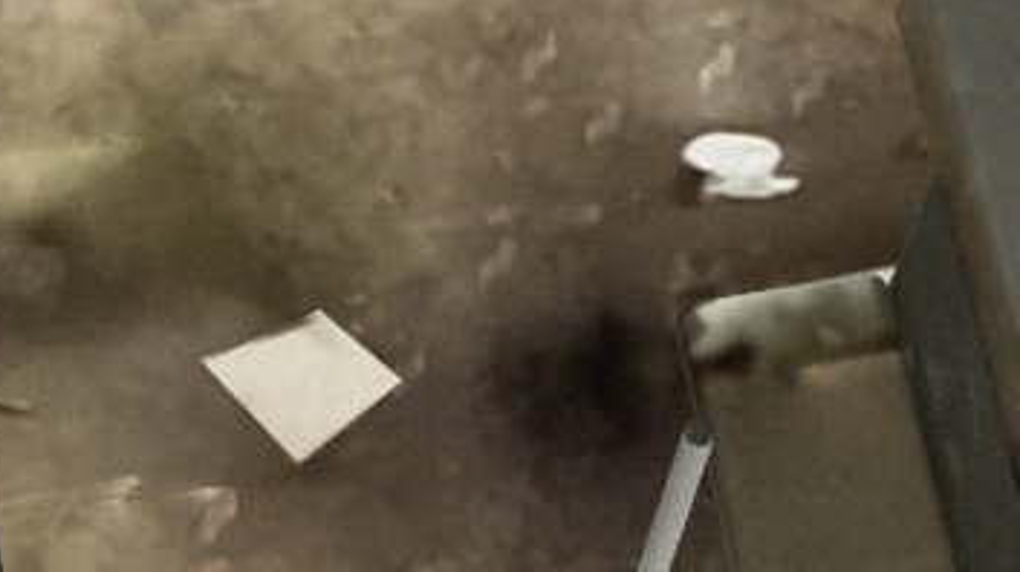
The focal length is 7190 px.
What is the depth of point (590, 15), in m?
5.108
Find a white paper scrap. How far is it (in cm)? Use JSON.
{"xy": [304, 359], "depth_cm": 499.5}
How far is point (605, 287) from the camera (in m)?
5.023
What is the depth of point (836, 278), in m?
5.028
